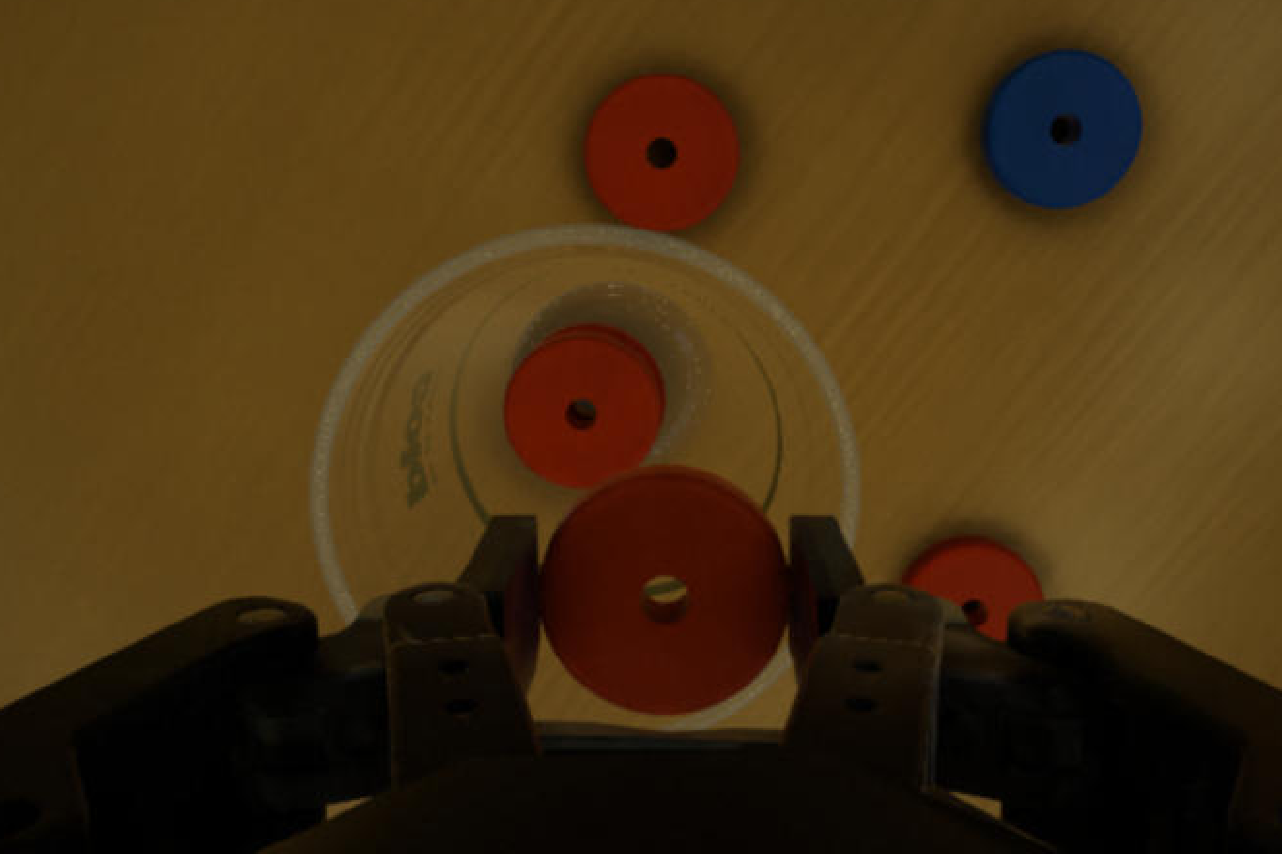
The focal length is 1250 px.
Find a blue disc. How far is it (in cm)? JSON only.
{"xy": [1058, 78], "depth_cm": 29.9}
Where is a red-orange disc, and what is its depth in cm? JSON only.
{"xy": [636, 103], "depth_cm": 29.8}
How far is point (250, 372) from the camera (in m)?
0.32
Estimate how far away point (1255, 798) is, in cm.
9.9
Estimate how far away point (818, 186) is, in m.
0.31
